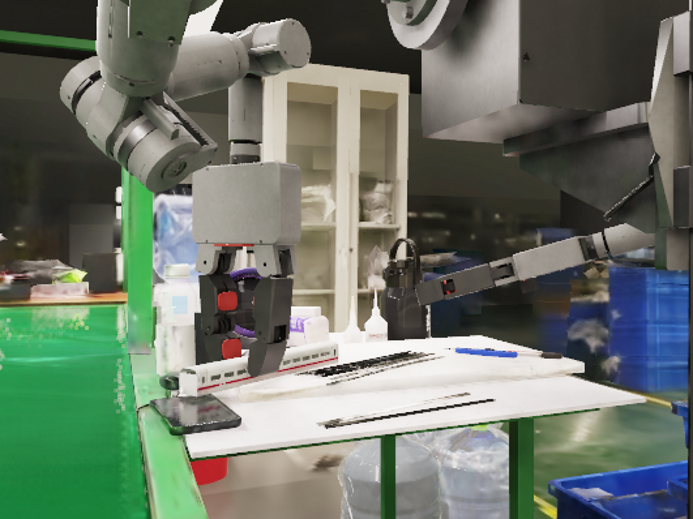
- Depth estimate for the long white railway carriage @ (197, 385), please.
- Roughly 92.2 cm.
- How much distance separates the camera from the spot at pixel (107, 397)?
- Roughly 101.1 cm.
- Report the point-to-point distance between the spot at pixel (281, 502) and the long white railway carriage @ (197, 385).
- Roughly 187.9 cm.
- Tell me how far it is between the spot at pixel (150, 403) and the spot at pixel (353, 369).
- Roughly 30.4 cm.
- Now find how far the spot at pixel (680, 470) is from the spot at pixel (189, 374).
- Roughly 113.5 cm.
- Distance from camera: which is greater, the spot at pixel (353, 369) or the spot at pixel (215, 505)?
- The spot at pixel (215, 505).
